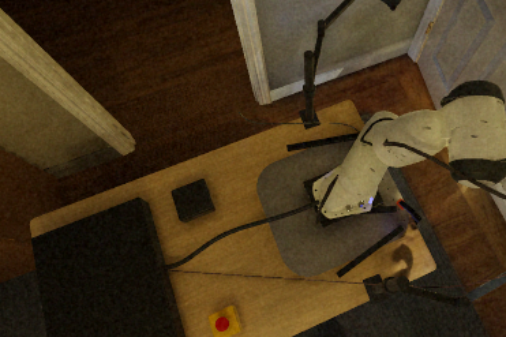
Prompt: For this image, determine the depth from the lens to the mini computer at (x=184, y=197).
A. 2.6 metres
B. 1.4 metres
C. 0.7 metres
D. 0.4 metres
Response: B. 1.4 metres

